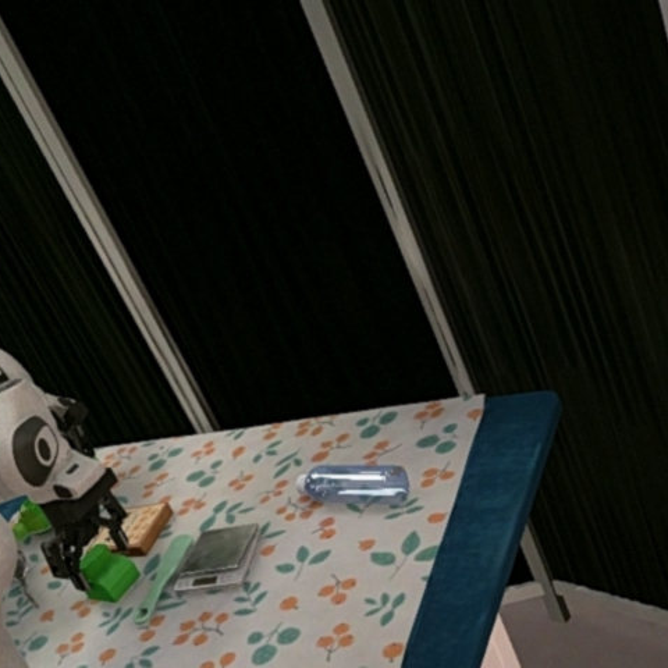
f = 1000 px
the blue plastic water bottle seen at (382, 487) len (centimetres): 16
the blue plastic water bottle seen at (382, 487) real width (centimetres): 6
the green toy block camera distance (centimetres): 150
